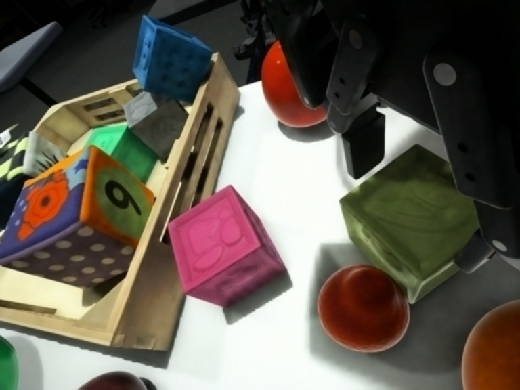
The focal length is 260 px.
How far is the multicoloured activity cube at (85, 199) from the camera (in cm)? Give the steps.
Real span ≈ 11.1 cm
Opposite edges: (54, 280), (104, 152)
Span in pixels = √((104 - 54)² + (280 - 152)²) = 137 px
Depth = focal length · real span / span in pixels = 260 · 11.1 / 137 = 21.1 cm
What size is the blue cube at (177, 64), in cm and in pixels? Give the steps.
Real span ≈ 7.5 cm
Opposite edges: (136, 50), (205, 74)
Span in pixels = √((205 - 136)² + (74 - 50)²) = 73 px
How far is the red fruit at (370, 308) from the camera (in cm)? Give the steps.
Real span ≈ 4.3 cm
Opposite edges: (317, 308), (408, 308)
Span in pixels = 408 - 317 = 91 px
Depth = focal length · real span / span in pixels = 260 · 4.3 / 91 = 12.3 cm
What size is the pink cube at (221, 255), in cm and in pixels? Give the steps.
Real span ≈ 7.4 cm
Opposite edges: (192, 207), (246, 296)
Span in pixels = √((246 - 192)² + (296 - 207)²) = 104 px
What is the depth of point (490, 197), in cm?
6.3
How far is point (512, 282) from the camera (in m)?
0.142
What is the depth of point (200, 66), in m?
0.259
